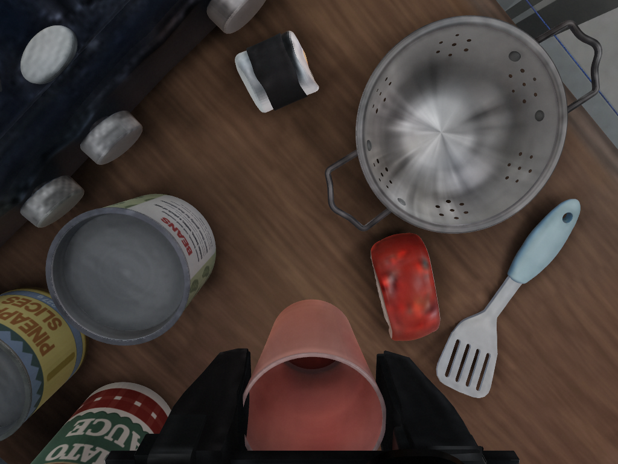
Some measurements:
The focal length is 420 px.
Question: Is my end effector aligned on the silver bowl at (x=437, y=121) inside 5 centimeters?
Answer: Nope.

Question: You're looking through the wrist camera. How would you move to aim straight at the spatula at (x=553, y=238)?
Answer: Right by 13.1 centimeters; up by 2.6 centimeters.

Question: how far till the fingertips are even with the spatula at (x=553, y=238)
Answer: 9.5 centimeters.

Question: Distance of the silver bowl at (x=437, y=121) from the lens?
Answer: 22.2 centimeters.

